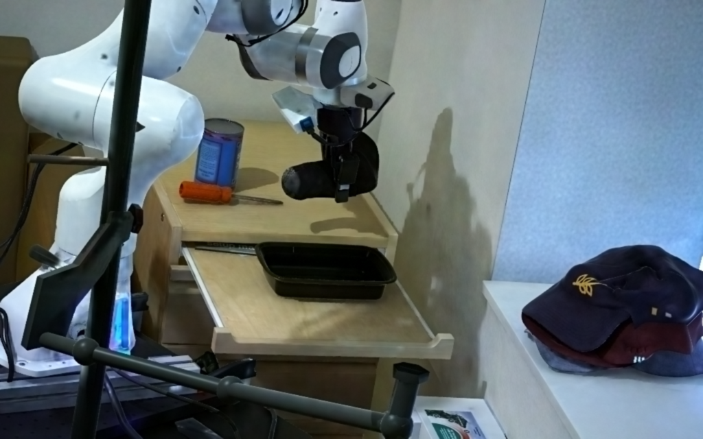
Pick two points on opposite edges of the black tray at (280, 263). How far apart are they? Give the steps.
Real size ~ 22.5 cm
Opposite edges: (262, 268), (396, 273)
Apparent size = sqrt((396 - 262)**2 + (273 - 268)**2) = 134 px
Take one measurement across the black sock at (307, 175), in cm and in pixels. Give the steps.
Real size ~ 6.0 cm
Opposite edges: (306, 162), (309, 198)
Apparent size = sqrt((309 - 306)**2 + (198 - 162)**2) = 36 px
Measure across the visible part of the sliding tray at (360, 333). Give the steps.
Real size ~ 40.4 cm
Opposite edges: (203, 297), (453, 343)
Apparent size = sqrt((453 - 203)**2 + (343 - 297)**2) = 254 px
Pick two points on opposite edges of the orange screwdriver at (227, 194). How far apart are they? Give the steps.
Real size ~ 18.6 cm
Opposite edges: (179, 188), (283, 202)
Apparent size = sqrt((283 - 179)**2 + (202 - 188)**2) = 105 px
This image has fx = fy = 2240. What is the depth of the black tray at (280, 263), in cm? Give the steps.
Distance = focal length * real size / apparent size = 2240 * 22.5 / 134 = 376.1 cm
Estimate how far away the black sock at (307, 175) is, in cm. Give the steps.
Distance = focal length * real size / apparent size = 2240 * 6.0 / 36 = 373.3 cm
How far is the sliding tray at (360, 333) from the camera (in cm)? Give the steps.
Distance = focal length * real size / apparent size = 2240 * 40.4 / 254 = 356.3 cm
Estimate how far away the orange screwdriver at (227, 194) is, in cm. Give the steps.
Distance = focal length * real size / apparent size = 2240 * 18.6 / 105 = 396.8 cm
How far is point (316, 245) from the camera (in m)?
3.715
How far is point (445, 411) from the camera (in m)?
3.509
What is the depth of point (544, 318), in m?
3.334
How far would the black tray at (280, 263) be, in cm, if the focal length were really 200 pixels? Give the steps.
Distance = focal length * real size / apparent size = 200 * 22.5 / 134 = 33.6 cm
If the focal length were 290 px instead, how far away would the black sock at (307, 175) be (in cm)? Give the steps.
Distance = focal length * real size / apparent size = 290 * 6.0 / 36 = 48.3 cm
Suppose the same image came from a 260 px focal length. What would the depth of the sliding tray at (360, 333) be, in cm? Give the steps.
Distance = focal length * real size / apparent size = 260 * 40.4 / 254 = 41.4 cm
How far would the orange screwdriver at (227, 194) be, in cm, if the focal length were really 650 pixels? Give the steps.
Distance = focal length * real size / apparent size = 650 * 18.6 / 105 = 115.1 cm
